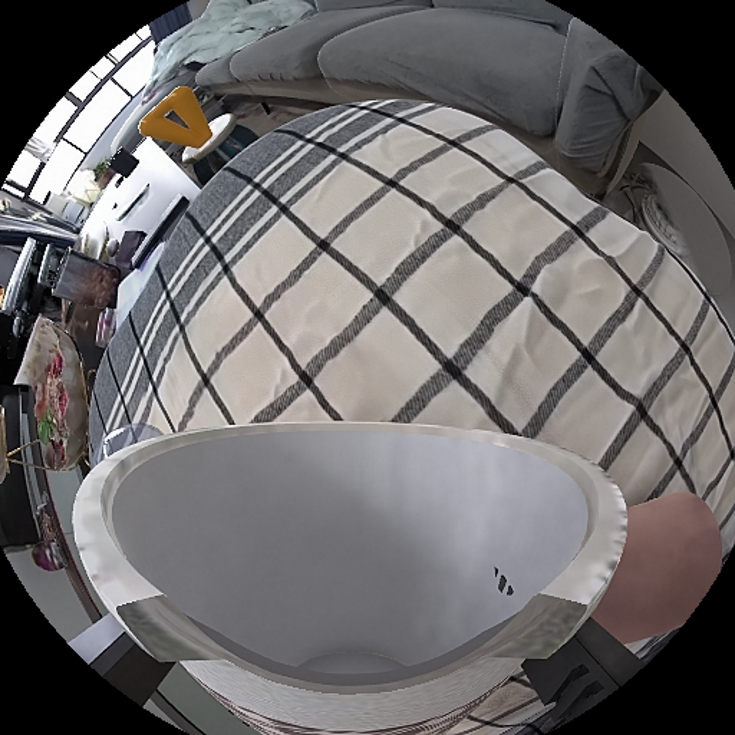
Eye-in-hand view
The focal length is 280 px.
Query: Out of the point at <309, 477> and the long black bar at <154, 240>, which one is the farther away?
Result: The long black bar at <154, 240>.
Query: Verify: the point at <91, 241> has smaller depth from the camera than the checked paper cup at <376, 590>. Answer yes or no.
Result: No.
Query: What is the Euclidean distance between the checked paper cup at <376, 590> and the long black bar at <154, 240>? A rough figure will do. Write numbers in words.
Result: Fifty-five centimetres.
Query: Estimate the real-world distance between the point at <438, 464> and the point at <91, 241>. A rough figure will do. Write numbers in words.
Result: One hundred two centimetres.
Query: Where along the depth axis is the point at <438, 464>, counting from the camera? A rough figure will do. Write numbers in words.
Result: Seven centimetres.
